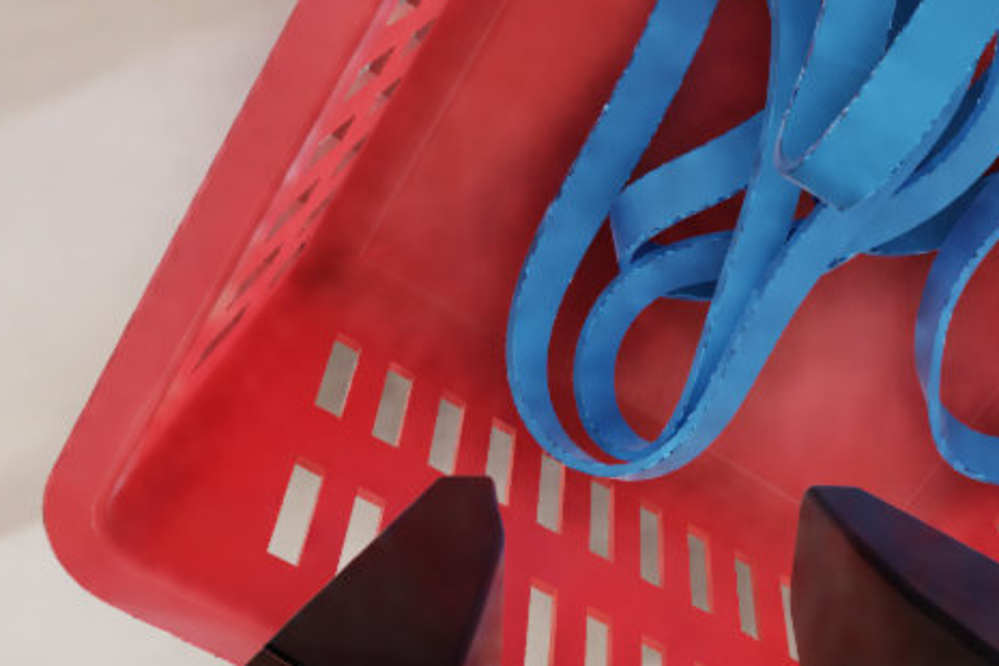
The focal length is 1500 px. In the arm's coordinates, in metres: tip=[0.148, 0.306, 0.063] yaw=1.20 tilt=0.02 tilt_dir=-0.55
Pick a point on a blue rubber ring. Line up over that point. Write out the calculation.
Blue rubber ring: pixel (763, 316)
Where the gripper would land: (582, 249)
Error right in the picture ≈ 0.018 m
Error up in the picture ≈ 0.001 m
Picture right, in the arm's axes = (cos(yaw), sin(yaw)) = (cos(1.20), sin(1.20)) = (0.362, 0.932)
Picture up, in the arm's axes = (-sin(yaw), cos(yaw)) = (-0.932, 0.362)
Move = error right * picture right + error up * picture up = 0.018 * (0.362, 0.932) + 0.001 * (-0.932, 0.362) = (0.006, 0.017) m
New position = tip + move = (0.148, 0.306) + (0.006, 0.017) = (0.154, 0.323) m
Length of the move = sqrt(0.006^2 + 0.017^2) = 0.018 m
Lined up to begin with (within 0.02 m)? 0.018 < 0.02, so yes
